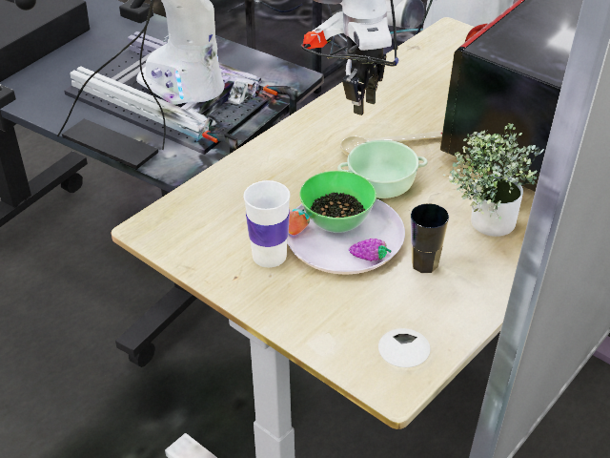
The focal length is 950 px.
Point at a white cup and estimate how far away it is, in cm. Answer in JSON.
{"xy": [259, 220], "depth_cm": 180.2}
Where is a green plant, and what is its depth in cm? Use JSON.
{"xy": [490, 213], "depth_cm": 191.4}
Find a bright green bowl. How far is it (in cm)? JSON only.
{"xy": [315, 187], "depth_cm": 201.0}
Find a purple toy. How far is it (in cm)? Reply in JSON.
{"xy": [375, 250], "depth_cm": 187.0}
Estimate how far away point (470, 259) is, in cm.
190.3
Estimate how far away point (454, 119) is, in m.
2.071
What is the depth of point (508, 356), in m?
1.608
